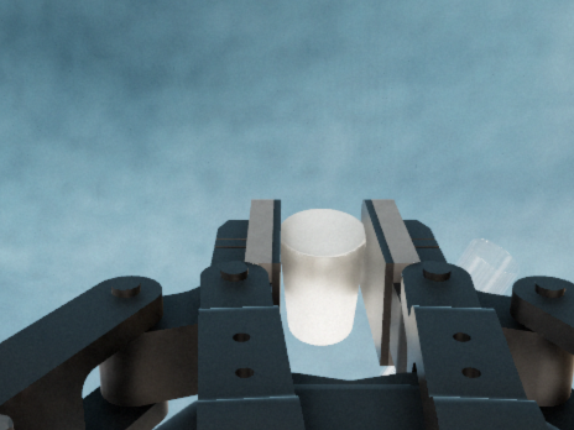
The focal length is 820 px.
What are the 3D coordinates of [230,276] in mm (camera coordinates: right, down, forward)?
(-10, 11, 142)

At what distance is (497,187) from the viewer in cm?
28.4

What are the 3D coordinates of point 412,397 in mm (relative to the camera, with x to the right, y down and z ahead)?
(17, 25, 112)

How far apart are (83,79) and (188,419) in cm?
17.7

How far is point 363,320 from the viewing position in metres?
0.315

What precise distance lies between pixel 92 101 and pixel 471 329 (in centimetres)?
18.0

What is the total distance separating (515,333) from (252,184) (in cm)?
15.6

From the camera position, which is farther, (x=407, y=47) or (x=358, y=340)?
(x=358, y=340)

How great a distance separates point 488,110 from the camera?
0.882 feet

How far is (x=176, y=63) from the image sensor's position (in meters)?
0.258

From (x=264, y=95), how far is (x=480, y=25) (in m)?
0.071

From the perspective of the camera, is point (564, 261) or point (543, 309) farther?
point (564, 261)

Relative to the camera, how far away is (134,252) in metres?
0.296

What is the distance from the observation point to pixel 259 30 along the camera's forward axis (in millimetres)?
253

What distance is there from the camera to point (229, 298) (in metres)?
0.136

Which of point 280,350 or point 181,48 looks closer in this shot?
point 280,350

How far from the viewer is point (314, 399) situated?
0.365 feet
